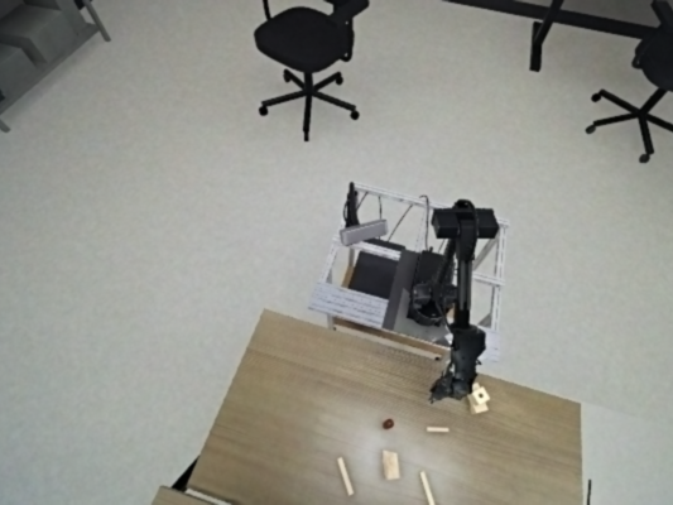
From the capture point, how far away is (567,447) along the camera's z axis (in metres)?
0.760

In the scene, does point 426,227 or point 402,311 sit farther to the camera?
point 426,227

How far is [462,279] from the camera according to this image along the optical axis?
1.947 feet

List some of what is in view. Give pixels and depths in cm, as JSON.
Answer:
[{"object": "wooden block", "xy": [392, 457], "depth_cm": 73.2}]

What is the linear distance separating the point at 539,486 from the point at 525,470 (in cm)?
3.8

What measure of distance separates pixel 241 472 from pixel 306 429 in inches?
5.96

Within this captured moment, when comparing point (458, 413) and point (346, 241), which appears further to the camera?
point (458, 413)

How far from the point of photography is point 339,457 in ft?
2.497

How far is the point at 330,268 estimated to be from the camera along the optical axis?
1006mm

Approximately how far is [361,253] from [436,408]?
618mm

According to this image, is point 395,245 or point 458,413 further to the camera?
point 395,245

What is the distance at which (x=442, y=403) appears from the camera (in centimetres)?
81.0

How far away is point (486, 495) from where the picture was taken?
0.721 metres

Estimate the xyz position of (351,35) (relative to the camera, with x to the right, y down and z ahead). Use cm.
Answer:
(7.8, -109.9, 179.6)

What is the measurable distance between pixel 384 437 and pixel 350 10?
1799mm

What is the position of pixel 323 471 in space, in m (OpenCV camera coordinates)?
(-0.026, 0.462, 0.749)

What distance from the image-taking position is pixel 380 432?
78.3cm

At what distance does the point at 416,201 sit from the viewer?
3.594ft
